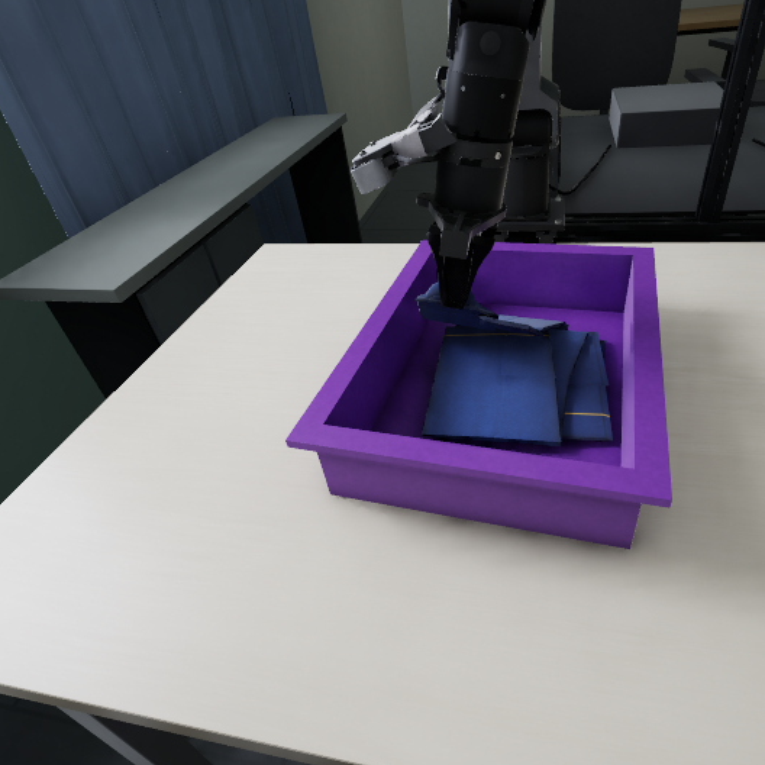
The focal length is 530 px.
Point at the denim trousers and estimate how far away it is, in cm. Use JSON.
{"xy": [544, 358], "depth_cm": 53.2}
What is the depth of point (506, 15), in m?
0.349
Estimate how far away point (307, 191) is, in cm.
191.7
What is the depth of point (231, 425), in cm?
54.5
